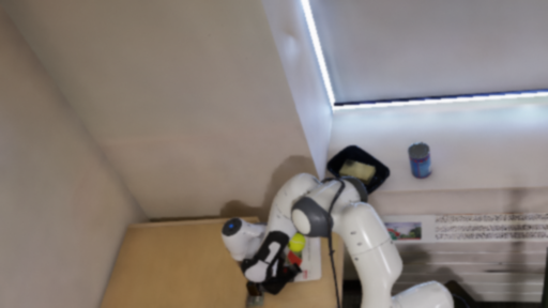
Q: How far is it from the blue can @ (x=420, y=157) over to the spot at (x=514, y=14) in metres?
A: about 0.56 m
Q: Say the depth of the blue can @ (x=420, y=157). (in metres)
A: about 2.18 m
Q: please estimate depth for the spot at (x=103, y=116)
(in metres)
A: about 2.22 m
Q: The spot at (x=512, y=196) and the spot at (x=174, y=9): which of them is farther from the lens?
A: the spot at (x=512, y=196)
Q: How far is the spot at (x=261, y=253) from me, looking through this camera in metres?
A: about 1.81 m
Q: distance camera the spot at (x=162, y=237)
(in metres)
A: about 2.45 m
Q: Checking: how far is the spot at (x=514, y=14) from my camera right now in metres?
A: about 2.10 m
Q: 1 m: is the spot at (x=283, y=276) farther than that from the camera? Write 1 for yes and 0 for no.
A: 1
